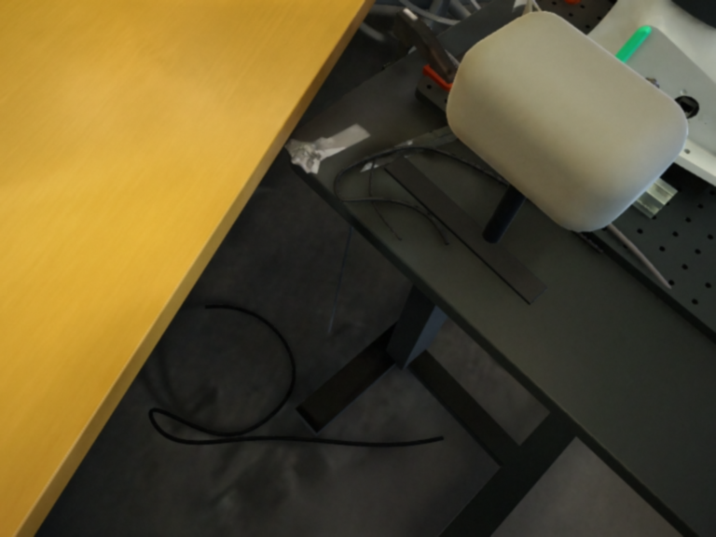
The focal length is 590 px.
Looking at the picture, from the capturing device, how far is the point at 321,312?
5.055ft

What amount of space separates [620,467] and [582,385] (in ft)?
0.23

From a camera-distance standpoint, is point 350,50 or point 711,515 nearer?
point 711,515

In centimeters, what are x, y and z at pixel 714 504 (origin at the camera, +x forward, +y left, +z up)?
(46.1, -27.7, -18.4)

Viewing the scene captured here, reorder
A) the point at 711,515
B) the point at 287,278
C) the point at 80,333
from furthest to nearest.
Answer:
the point at 287,278
the point at 711,515
the point at 80,333

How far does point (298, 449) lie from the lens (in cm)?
137.4

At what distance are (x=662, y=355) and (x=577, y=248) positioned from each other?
0.12 metres

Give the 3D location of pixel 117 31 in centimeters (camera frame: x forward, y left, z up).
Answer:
(56.6, 22.9, 22.7)

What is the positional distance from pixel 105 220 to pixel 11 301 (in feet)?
0.29

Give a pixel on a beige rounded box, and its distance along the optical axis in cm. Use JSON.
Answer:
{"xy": [531, 127], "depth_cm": 37.7}

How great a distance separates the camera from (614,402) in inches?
19.37

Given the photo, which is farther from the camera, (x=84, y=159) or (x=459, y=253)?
(x=459, y=253)

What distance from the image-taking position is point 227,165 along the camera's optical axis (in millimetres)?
508

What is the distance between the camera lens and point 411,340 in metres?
1.27

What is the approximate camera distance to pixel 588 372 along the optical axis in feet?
1.65

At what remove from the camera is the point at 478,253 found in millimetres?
542

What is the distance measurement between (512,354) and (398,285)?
1102 mm

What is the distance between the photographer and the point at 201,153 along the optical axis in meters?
0.51
